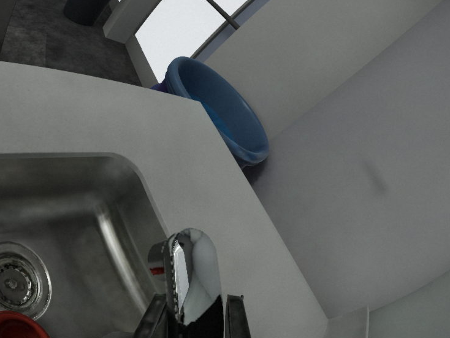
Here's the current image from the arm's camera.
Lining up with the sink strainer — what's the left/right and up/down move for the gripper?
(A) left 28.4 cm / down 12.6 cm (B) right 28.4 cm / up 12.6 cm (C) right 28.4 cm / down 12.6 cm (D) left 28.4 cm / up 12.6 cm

A

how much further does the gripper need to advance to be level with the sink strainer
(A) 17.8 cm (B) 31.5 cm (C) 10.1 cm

C

